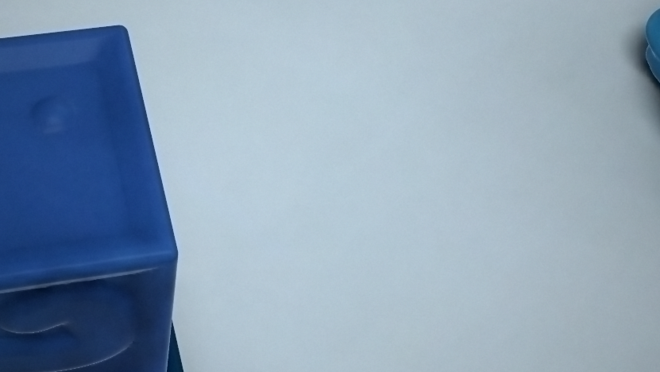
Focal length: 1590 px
viewer distance to point [457, 191]:
42.2 cm
viewer distance to point [518, 114]:
43.9 cm
viewer distance to point [383, 120]:
43.2 cm
viewer distance to point [9, 91]:
29.1 cm
viewer distance to point [643, 157]:
43.6 cm
viewer distance to point [1, 300]:
27.5 cm
point [445, 56] observed depth:
44.7 cm
distance point [643, 157] to point [9, 91]:
20.5 cm
